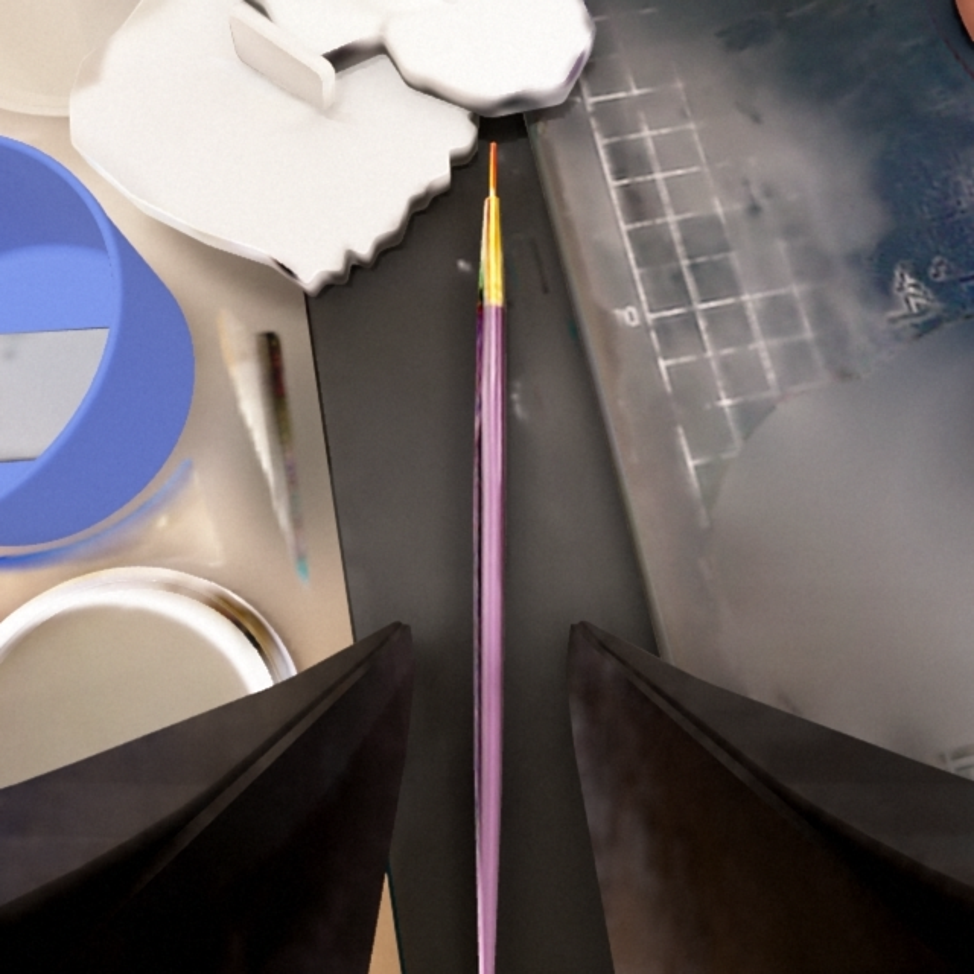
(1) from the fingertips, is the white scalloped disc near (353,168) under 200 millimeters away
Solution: yes
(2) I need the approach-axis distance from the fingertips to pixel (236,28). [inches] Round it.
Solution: 3 inches
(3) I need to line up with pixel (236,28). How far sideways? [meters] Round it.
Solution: left by 0.05 meters
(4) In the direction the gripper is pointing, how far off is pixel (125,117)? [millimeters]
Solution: 86 millimeters
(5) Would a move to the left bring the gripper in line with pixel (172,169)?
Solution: yes
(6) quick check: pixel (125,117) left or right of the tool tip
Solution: left
